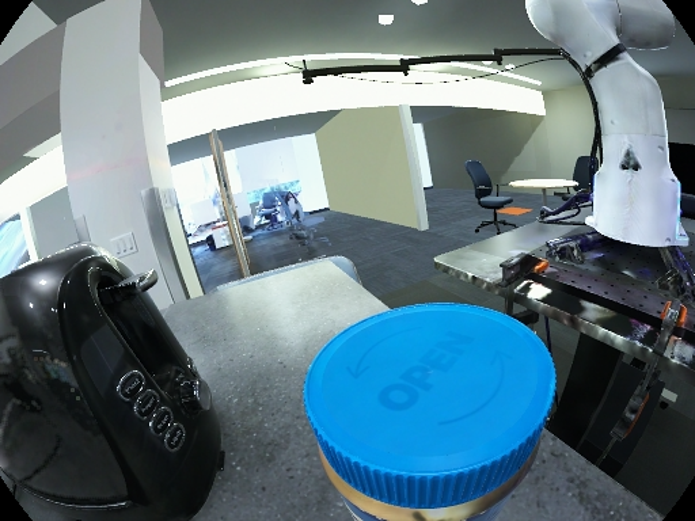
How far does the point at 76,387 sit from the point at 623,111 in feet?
1.800

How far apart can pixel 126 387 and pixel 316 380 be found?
4.63 inches

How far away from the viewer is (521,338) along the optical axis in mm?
72

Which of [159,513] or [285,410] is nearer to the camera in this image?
[159,513]

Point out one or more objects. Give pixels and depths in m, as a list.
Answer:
- container (487, 390): 0.059 m

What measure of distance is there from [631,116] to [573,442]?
0.502m

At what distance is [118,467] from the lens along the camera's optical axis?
3.42 inches

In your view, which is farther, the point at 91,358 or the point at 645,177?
the point at 645,177

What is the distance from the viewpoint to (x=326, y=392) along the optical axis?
70mm

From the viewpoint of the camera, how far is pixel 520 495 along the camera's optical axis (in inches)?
3.97

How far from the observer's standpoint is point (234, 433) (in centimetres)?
19.3

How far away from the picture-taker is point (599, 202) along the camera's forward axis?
290mm

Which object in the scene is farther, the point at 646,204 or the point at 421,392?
the point at 646,204

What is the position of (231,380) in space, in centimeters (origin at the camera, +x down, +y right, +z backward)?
(12.8, -12.4, -26.5)

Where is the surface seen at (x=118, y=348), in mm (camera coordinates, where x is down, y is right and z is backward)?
(47, -124, -112)

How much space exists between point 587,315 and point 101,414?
1.359ft

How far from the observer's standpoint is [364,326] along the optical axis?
0.100 m

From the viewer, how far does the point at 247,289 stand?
531mm
